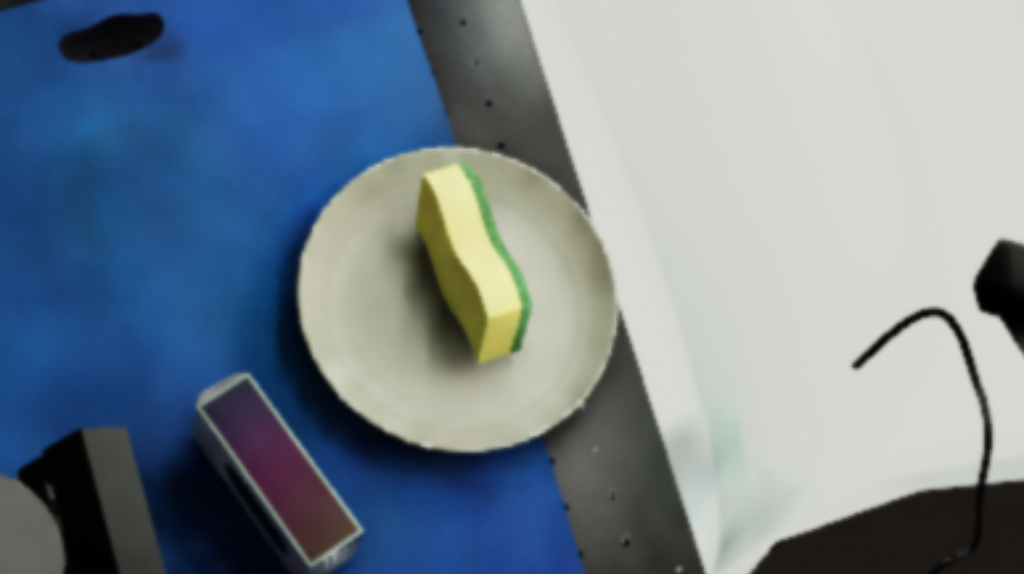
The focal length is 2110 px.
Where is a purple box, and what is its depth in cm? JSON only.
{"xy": [297, 517], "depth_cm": 119.9}
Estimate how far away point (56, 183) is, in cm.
131.4
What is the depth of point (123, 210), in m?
1.313
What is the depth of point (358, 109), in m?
1.350
